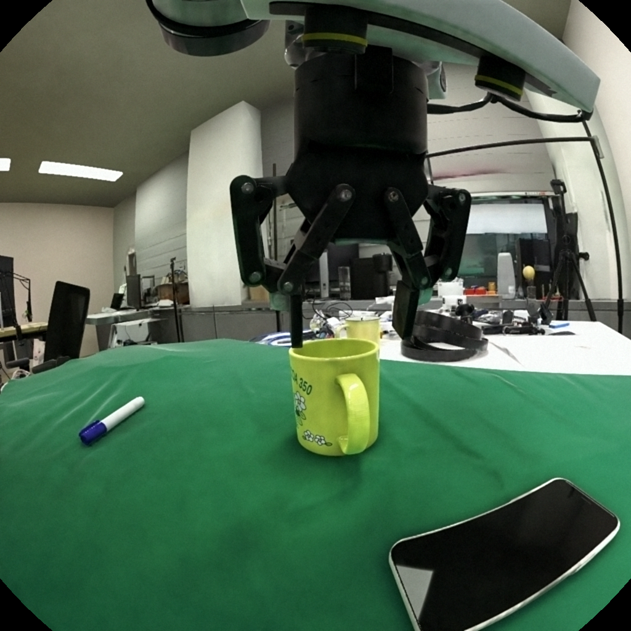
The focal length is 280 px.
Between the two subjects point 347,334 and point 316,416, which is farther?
point 347,334

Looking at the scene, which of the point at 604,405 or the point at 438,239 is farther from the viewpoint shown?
the point at 604,405

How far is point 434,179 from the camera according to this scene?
1.708 metres

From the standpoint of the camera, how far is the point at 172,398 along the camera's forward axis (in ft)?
1.246

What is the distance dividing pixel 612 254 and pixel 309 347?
195.6 cm

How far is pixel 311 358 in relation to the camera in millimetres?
230

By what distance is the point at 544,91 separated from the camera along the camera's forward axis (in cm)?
6.5

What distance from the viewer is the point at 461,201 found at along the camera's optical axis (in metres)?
0.145

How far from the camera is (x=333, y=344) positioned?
30.6 centimetres

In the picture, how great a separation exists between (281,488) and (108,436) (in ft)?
0.739

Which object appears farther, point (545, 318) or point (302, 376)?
point (545, 318)

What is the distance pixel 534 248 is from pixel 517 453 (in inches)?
63.86

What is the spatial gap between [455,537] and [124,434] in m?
0.338

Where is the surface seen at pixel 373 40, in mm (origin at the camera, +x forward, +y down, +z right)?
(76, -113, 24)

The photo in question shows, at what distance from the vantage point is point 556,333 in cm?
66.9

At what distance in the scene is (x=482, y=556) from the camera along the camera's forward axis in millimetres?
94

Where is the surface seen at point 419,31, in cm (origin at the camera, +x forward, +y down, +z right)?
(5.3, -9.0, 3.3)
